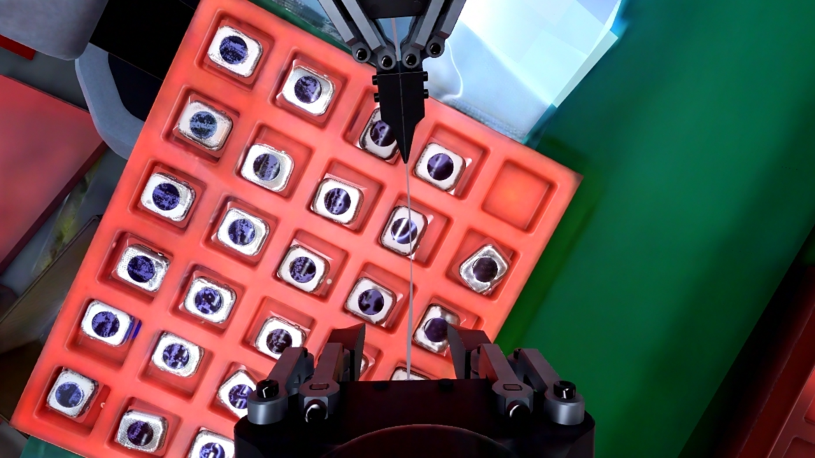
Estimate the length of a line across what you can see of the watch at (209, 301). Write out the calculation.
Real size ≈ 4.4 cm
Opposite edges: (201, 319), (219, 279)
Apparent size = √((219 − 201)² + (319 − 279)²) = 44 px
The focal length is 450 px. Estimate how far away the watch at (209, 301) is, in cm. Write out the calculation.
Depth = focal length × real size / apparent size = 450 × 4.4 / 44 = 45.0 cm
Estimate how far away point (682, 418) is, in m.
0.49
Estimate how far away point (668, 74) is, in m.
0.46
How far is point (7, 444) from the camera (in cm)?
123.6
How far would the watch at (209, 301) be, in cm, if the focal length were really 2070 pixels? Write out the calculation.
Depth = focal length × real size / apparent size = 2070 × 4.4 / 44 = 207.0 cm
